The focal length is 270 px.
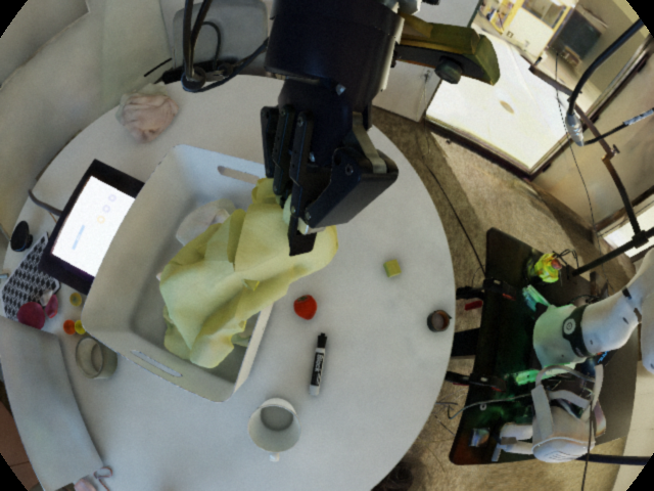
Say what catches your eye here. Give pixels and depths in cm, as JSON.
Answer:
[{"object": "yellow cloth", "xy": [220, 270], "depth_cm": 17.4}, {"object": "round hollow container", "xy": [85, 343], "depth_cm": 37.0}, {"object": "white cup", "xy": [267, 432], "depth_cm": 38.2}, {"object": "crumpled cloth", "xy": [150, 100], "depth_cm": 62.8}]

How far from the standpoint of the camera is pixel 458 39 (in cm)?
11.1

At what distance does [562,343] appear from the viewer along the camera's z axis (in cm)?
39.7

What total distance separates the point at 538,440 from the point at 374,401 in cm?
33.5

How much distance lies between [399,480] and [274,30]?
61.08 inches

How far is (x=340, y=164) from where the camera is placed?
12.2cm

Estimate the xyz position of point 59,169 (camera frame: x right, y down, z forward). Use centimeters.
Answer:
(-90.3, -25.7, 54.9)

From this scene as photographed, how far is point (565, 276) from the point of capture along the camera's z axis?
62.8 centimetres

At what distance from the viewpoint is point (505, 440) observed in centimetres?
37.8

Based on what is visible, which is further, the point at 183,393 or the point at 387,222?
the point at 387,222

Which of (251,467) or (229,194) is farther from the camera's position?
(229,194)

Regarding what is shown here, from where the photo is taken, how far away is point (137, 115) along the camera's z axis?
0.593 m

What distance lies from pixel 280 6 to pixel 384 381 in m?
0.562

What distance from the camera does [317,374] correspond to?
17.71 inches

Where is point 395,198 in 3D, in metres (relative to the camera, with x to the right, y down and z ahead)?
(0.175, -0.118, 0.654)

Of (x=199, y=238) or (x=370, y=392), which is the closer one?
(x=199, y=238)

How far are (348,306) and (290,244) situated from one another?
36.5 centimetres

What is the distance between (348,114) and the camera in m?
0.119
